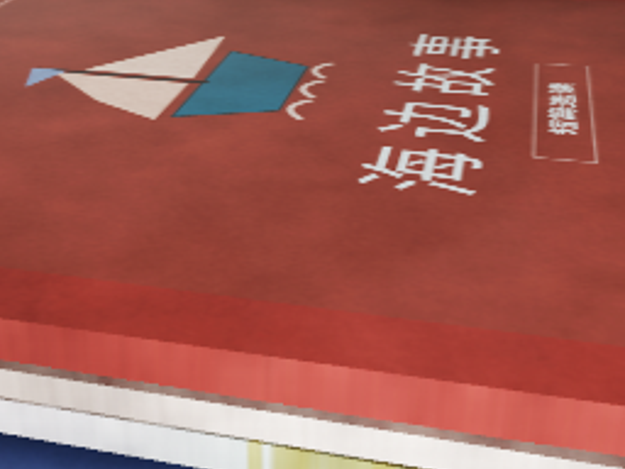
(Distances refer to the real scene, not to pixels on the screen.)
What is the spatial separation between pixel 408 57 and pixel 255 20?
41 mm

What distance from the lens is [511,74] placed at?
0.187 m

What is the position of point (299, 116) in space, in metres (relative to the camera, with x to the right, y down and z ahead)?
(-0.002, -0.020, 0.168)

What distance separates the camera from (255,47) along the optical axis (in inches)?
7.93

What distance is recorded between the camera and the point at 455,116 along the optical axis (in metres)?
0.169

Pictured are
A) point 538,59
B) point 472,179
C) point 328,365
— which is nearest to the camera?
point 328,365

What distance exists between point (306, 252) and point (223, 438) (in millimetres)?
27

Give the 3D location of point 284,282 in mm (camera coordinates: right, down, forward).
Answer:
(-3, 6, 120)

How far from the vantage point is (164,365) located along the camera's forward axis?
10.9 centimetres

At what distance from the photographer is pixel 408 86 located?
0.594 ft

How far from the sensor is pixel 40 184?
0.144 m

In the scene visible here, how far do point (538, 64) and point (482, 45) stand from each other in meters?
0.015

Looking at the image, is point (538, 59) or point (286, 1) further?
point (286, 1)

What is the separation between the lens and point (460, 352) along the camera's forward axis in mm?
107

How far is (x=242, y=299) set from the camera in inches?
4.57

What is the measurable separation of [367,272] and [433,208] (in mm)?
21

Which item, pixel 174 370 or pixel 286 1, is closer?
pixel 174 370

